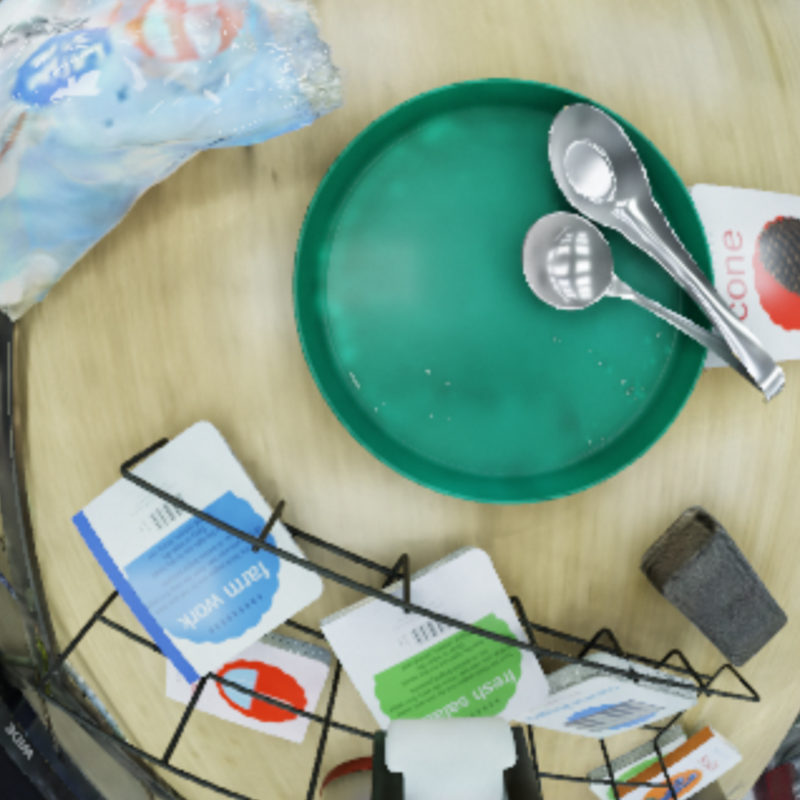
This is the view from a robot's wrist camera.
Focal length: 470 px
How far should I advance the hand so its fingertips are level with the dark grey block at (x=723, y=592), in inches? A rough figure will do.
The dark grey block at (x=723, y=592) lies ahead of the gripper tips, along the gripper axis, by 4in.
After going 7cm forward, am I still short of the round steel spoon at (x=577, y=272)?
Yes
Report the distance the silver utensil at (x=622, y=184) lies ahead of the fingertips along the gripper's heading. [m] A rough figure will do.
Looking down the gripper's axis, the fingertips are behind the silver utensil at (x=622, y=184) by 0.12m.
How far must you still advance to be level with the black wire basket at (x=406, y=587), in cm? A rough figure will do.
The approach depth from the fingertips to the black wire basket at (x=406, y=587) is about 10cm.
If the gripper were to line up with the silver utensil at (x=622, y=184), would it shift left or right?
To reach the silver utensil at (x=622, y=184), the hand has to go right.
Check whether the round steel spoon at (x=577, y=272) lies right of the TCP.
Yes
